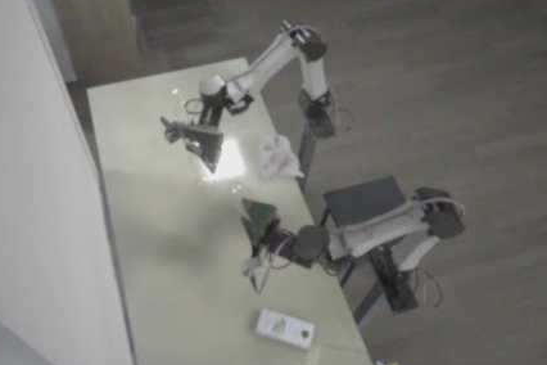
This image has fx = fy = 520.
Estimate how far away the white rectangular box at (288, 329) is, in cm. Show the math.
Real size ~ 14.5 cm
Edges: (259, 320), (311, 337)
Size in the image = sqrt((311 - 259)**2 + (337 - 320)**2) = 55 px
Distance = focal length * real size / size in the image = 520 * 14.5 / 55 = 137.1 cm
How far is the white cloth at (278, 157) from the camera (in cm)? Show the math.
Real size ~ 13.4 cm
Edges: (277, 134), (280, 177)
Size in the image = sqrt((280 - 277)**2 + (177 - 134)**2) = 43 px
Distance = focal length * real size / size in the image = 520 * 13.4 / 43 = 162.0 cm
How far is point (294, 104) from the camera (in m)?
2.755
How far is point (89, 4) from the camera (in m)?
2.393
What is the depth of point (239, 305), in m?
1.426
